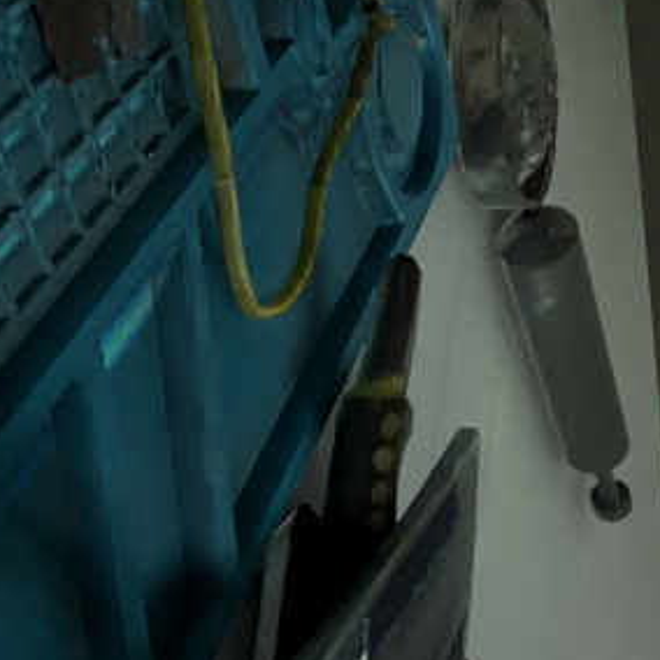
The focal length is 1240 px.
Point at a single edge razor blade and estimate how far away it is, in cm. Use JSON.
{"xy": [75, 22], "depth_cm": 12.6}
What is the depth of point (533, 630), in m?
0.33
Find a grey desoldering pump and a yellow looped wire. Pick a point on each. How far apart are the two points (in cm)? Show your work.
Grey desoldering pump: pixel (563, 291), depth ≈ 29.1 cm
Yellow looped wire: pixel (303, 273), depth ≈ 17.7 cm
Gap across the image ≈ 6.6 cm
Depth gap = 29.1 - 17.7 = 11.4 cm
Straight-line distance = √(gap across the image² + depth gap²) = √(6.6² + 11.4²) = 13.2 cm
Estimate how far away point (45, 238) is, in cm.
12.6
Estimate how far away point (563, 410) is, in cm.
33.1
